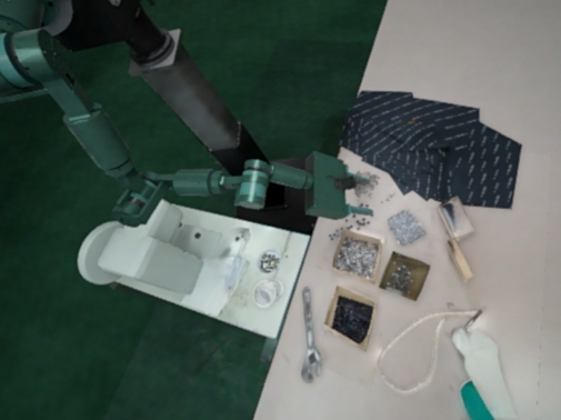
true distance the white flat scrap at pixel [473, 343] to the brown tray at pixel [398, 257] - 0.36 metres
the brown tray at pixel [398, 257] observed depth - 1.25 metres
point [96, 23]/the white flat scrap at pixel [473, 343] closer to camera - Point [96, 23]
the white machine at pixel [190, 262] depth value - 1.42 metres
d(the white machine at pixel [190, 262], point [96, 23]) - 0.87 metres
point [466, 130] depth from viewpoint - 1.34 metres
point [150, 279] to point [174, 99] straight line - 0.61 metres
